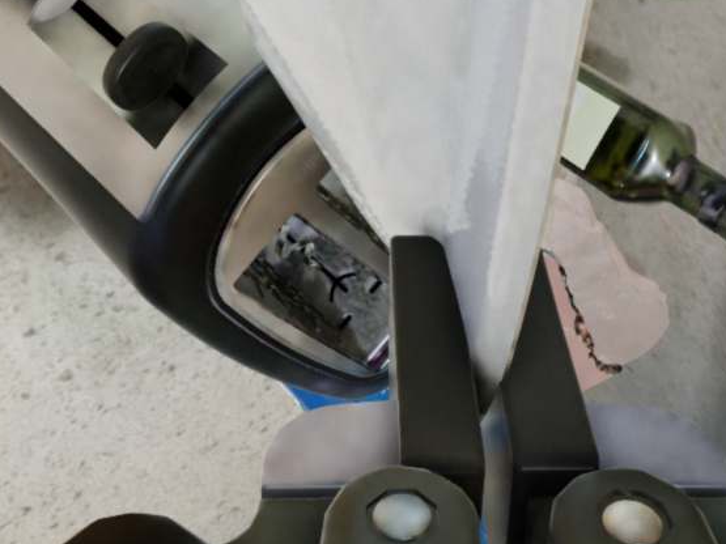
Please give distance of the green bottle at pixel (611, 139) from point (155, 351). Roughly is fine.
approximately 35 centimetres
In this image, which is closer: the green bottle at pixel (611, 139) or point (255, 378)?
the green bottle at pixel (611, 139)
What's the camera's distance to point (523, 75)? Roughly is fine.
approximately 6 centimetres
By how much does the camera's distance to point (155, 351) exceed its distance to point (296, 229)? Roughly is fine.
approximately 12 centimetres
What's the spatial distance between point (523, 75) and point (360, 534)? Roughly is fine.
approximately 3 centimetres
Checking: how far is point (255, 378) from point (296, 229)? Roughly is fine.
approximately 25 centimetres
distance point (326, 106) and point (475, 378)
Roughly is fine.
approximately 4 centimetres
